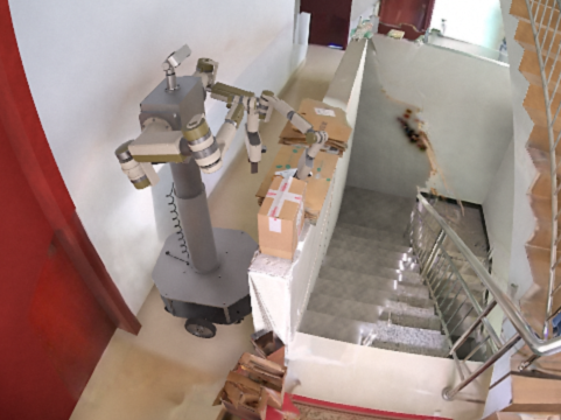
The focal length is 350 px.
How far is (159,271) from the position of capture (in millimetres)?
2012

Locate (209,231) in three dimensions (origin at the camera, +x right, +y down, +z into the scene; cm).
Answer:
(-37.7, 11.5, 183.9)

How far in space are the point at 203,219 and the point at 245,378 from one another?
80.6 cm

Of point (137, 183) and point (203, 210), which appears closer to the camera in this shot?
point (137, 183)

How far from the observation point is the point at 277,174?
1.829 metres

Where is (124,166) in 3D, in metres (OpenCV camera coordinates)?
(-0.511, -0.138, 1.067)

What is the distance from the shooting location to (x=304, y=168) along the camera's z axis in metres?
1.586

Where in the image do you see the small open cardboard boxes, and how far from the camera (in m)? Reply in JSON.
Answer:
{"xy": [236, 398], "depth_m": 1.494}

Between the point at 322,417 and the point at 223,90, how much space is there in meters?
1.823

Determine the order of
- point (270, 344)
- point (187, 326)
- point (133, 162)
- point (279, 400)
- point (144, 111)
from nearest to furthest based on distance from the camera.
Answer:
point (133, 162) → point (144, 111) → point (279, 400) → point (270, 344) → point (187, 326)

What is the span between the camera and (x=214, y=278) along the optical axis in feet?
6.529

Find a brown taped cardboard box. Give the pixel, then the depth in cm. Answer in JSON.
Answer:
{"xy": [273, 231], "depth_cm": 139.5}

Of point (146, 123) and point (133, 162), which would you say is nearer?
point (133, 162)

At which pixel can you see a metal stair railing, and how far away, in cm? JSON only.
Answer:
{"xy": [524, 328], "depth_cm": 115.3}

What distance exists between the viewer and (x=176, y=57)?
1157mm

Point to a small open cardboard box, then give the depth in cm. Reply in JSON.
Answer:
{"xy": [272, 350], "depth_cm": 191.5}

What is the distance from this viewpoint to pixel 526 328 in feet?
3.749

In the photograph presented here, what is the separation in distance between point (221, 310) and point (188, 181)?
35.24 inches

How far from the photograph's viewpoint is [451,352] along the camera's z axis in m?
1.943

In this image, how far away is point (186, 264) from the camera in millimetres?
2057

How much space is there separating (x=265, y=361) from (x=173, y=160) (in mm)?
1147
